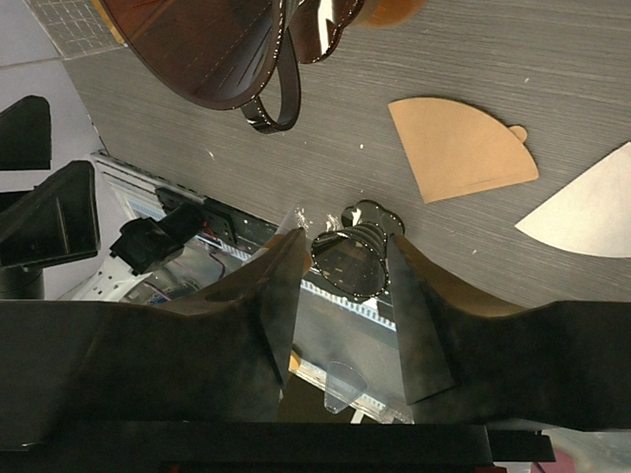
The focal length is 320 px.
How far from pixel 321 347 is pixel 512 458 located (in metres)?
0.731

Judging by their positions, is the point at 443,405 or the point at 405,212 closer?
the point at 443,405

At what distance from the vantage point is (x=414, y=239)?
0.407 m

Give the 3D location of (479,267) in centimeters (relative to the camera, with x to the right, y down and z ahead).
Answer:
(20.7, 3.8, 37.6)

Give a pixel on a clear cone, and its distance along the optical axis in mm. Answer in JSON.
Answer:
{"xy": [341, 380], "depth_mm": 734}

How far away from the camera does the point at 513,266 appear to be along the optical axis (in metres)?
0.349

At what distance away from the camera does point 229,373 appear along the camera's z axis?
69mm

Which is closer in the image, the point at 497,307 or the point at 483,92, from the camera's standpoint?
the point at 497,307

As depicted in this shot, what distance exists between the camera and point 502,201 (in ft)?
1.019

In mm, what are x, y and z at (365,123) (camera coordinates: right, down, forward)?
(57, -125, 346)

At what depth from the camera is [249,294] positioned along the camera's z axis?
8.0 cm

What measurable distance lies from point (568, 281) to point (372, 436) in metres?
0.405

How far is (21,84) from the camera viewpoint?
2.109ft

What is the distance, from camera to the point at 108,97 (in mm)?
594

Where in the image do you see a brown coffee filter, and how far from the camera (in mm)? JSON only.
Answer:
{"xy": [452, 156], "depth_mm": 308}

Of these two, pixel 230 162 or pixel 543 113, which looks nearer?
pixel 543 113

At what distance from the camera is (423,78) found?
28.5 cm

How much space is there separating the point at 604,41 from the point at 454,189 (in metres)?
0.163

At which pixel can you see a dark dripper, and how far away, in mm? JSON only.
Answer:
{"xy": [368, 275], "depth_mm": 410}

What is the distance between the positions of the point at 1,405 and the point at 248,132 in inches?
18.09
